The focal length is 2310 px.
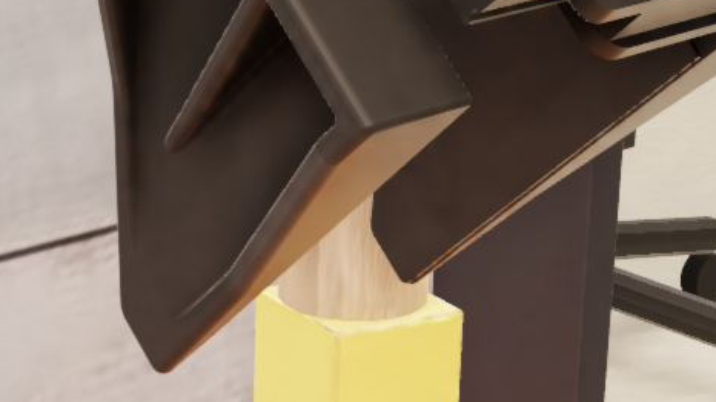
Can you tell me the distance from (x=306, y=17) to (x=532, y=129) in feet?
0.298

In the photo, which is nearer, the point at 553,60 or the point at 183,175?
the point at 183,175

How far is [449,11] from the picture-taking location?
36.7 cm

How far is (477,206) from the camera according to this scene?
370mm

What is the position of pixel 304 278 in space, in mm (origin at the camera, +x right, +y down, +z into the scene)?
(-10, 14, 419)

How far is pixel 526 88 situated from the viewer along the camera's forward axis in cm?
36.1

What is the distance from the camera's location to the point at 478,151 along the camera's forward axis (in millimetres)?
368

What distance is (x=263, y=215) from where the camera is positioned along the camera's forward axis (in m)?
0.314

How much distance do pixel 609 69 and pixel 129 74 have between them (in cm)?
7.5

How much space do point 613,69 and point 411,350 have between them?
91mm

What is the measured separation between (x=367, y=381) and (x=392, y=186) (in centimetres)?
5.2

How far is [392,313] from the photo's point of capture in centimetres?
42.0

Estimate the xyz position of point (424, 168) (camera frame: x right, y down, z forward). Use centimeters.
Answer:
(1.1, -0.5, 37.5)

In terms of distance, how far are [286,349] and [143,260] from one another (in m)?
0.097

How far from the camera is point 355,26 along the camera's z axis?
0.926ft

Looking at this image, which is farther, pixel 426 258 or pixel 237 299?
pixel 426 258

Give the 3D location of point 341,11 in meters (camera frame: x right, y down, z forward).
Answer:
(-0.002, -0.023, 0.282)

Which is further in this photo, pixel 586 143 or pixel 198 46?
pixel 586 143

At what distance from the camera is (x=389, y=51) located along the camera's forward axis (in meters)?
0.284

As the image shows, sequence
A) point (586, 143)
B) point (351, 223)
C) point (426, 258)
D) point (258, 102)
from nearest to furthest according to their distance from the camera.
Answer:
1. point (258, 102)
2. point (586, 143)
3. point (426, 258)
4. point (351, 223)

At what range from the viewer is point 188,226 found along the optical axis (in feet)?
1.068

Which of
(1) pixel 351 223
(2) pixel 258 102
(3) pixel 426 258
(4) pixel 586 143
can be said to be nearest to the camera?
(2) pixel 258 102

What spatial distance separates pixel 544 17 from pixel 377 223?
0.162 feet
